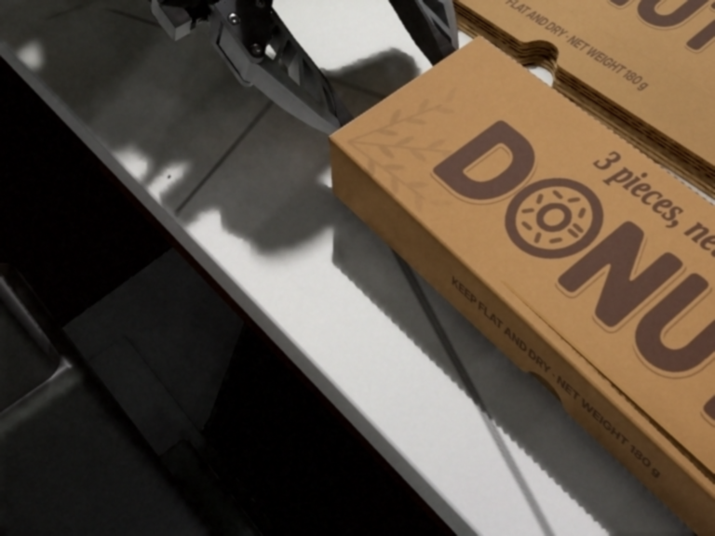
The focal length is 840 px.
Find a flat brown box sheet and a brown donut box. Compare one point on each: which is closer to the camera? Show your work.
Flat brown box sheet: pixel (637, 140), depth ≈ 42.8 cm
Brown donut box: pixel (502, 183), depth ≈ 36.1 cm
Depths: 36.1 < 42.8
Closer to the camera: brown donut box
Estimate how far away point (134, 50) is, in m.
0.497
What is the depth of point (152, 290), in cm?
124.0
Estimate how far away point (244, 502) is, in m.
1.056
